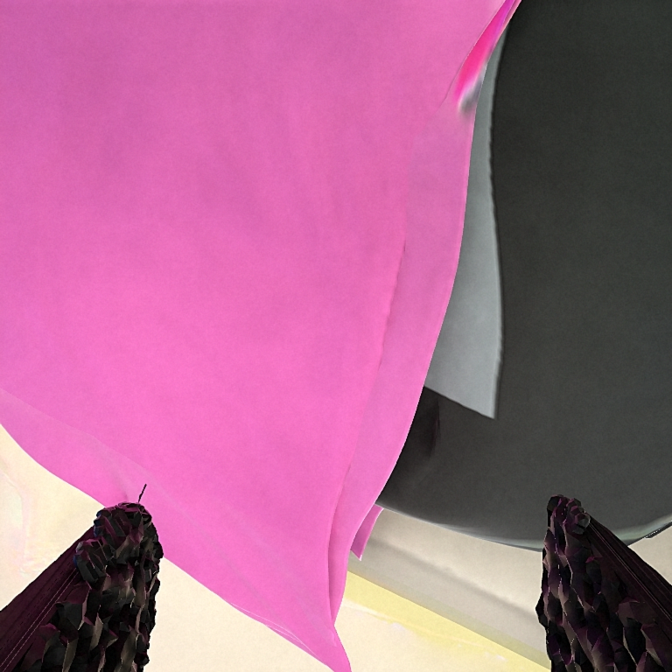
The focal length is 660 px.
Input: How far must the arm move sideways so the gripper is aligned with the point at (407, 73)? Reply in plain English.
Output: 0.4 inches right to line up with the point at (407, 73).
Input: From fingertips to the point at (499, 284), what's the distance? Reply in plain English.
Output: Close to 3.2 inches.
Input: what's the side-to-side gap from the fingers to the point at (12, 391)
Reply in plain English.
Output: It comes to 4.0 inches left.
